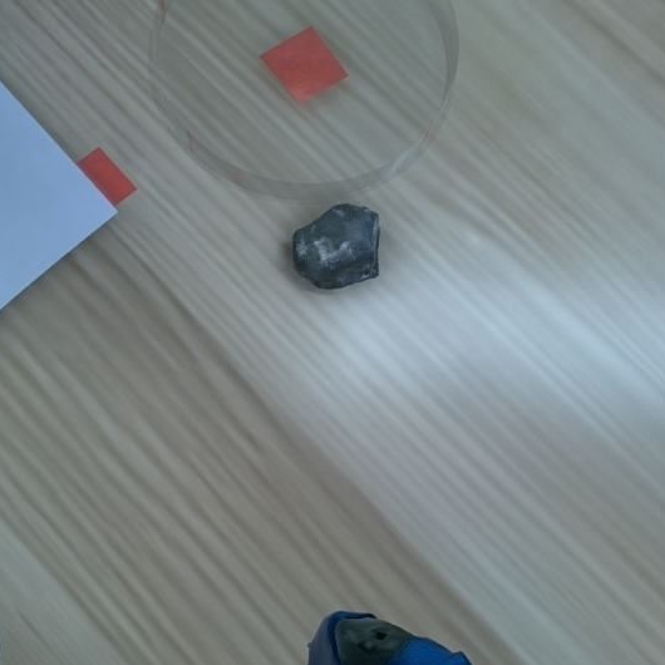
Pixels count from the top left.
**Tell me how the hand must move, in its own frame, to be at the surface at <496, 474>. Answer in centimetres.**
You'd move 8.9 centimetres right, 1.8 centimetres down and 9.2 centimetres forward.

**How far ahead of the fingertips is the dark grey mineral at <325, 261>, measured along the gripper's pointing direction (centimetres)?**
10.7 centimetres more.

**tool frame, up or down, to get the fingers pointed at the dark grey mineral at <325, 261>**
You'd move up.

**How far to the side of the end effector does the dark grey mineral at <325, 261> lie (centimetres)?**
Around 3.9 centimetres right.

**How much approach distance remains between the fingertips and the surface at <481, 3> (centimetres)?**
The surface at <481, 3>: 15.8 centimetres.

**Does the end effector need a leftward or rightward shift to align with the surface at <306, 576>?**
The answer is right.

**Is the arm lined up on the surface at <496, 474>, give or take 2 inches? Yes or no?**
no

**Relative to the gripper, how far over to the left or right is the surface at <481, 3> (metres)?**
0.094 metres right.

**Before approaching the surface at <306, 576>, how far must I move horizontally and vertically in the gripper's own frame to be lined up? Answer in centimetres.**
The in-plane displacement from the gripper axis to the surface at <306, 576> amounts to 3.3 centimetres right and 4.4 centimetres down.

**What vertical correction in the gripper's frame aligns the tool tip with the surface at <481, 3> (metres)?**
The TCP, moving up or down in gripper coordinates to center on the surface at <481, 3>, needs to go 0.122 metres up.

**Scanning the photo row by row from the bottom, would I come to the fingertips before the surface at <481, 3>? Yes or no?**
Yes.

